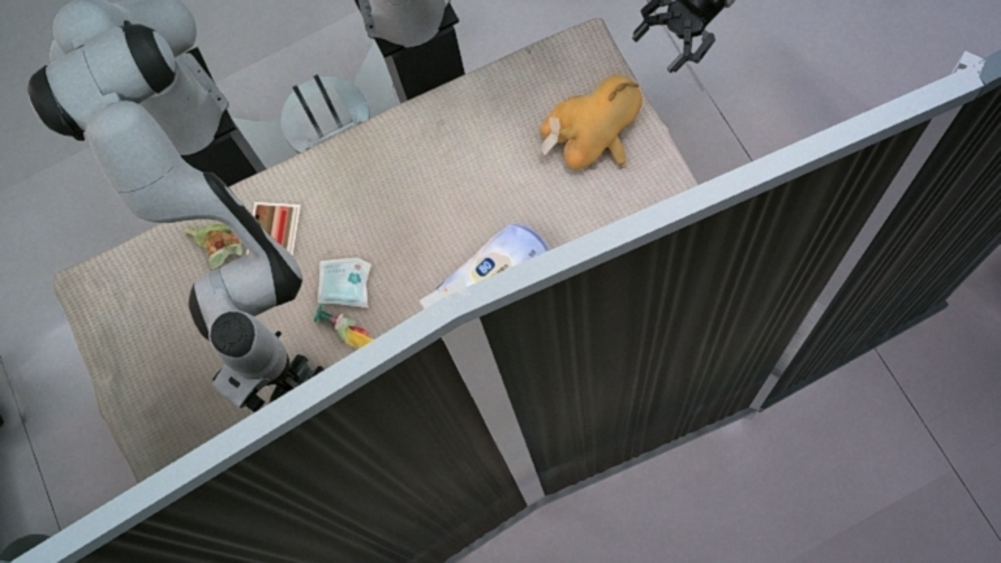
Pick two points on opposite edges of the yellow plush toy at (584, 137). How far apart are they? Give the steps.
Actual size ≈ 17.2 cm
Endpoints: (577, 169), (599, 83)
Apparent size = √((599 − 577)² + (169 − 83)²) = 89 px
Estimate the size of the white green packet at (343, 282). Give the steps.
Actual size ≈ 9.2 cm
Endpoints: (342, 304), (345, 258)
Apparent size = √((345 − 342)² + (304 − 258)²) = 46 px
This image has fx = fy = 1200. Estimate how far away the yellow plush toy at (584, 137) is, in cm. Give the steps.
Distance from the camera = focal length × actual size ÷ apparent size = 1200 × 17.2 ÷ 89 = 231.9 cm
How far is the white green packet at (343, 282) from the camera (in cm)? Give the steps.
Distance from the camera = focal length × actual size ÷ apparent size = 1200 × 9.2 ÷ 46 = 240.0 cm
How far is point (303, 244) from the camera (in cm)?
233.2
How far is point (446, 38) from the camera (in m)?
2.462
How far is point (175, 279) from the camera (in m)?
2.331
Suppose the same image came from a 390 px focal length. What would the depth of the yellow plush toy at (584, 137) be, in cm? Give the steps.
Distance from the camera = focal length × actual size ÷ apparent size = 390 × 17.2 ÷ 89 = 75.4 cm
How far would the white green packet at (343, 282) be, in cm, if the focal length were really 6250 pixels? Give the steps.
Distance from the camera = focal length × actual size ÷ apparent size = 6250 × 9.2 ÷ 46 = 1250.0 cm
